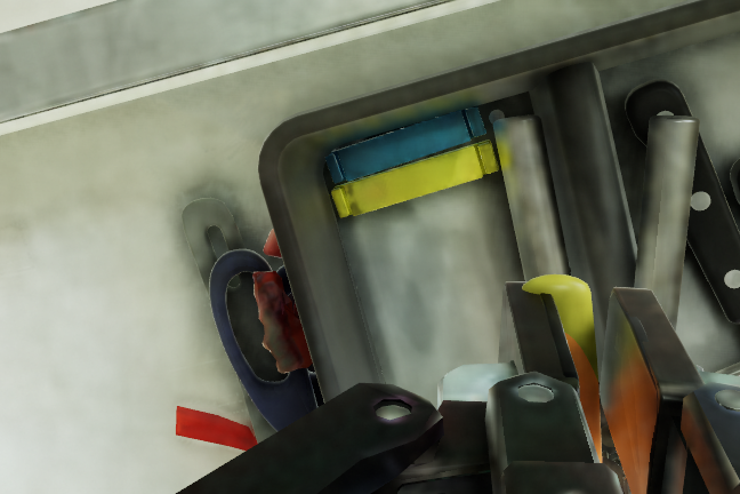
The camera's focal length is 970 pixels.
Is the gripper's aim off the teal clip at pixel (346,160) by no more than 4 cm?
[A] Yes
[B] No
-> B
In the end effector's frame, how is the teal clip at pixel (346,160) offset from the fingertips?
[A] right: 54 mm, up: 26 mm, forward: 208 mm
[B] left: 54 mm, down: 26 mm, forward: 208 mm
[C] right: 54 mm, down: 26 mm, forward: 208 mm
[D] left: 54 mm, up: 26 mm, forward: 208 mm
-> B
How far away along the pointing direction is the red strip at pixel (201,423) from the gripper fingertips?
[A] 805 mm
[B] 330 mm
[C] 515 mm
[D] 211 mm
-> D
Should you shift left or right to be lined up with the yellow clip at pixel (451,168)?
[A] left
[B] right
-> A
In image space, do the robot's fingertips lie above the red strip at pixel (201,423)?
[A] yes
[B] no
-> A
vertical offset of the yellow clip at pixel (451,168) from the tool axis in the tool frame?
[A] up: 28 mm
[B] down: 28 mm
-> B
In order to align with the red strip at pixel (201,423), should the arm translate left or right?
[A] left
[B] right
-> A
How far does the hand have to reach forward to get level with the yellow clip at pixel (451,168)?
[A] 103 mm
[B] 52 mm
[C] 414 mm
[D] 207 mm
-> D
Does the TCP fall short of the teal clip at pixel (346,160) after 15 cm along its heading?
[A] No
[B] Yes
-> B
